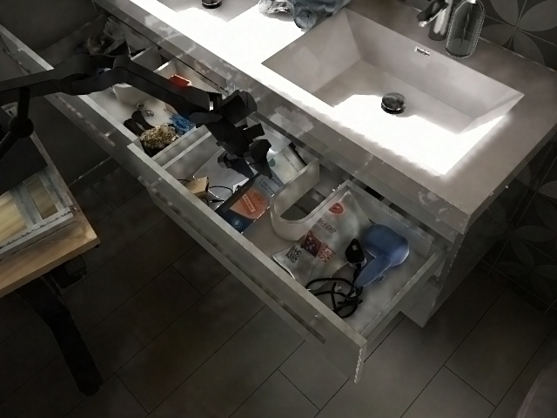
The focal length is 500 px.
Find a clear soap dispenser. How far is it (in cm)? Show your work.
Position in the image: (462, 16)
Edges: (450, 24), (480, 31)
Span in the image = √((480 − 450)² + (31 − 24)²) = 31 px
True span ≈ 7.3 cm
Depth = focal length × true span ÷ span in the image = 500 × 7.3 ÷ 31 = 117.7 cm
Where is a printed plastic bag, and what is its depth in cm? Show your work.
Position in the image: (333, 227)
Edges: (313, 225), (346, 263)
Span in the image = √((346 − 313)² + (263 − 225)²) = 50 px
True span ≈ 12.1 cm
Depth = focal length × true span ÷ span in the image = 500 × 12.1 ÷ 50 = 121.0 cm
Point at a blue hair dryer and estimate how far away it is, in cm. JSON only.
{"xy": [383, 238], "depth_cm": 119.1}
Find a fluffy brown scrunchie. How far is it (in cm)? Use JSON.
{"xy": [154, 134], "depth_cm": 148.3}
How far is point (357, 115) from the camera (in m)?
1.335
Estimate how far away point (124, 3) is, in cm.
154.9
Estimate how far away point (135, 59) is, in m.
1.642
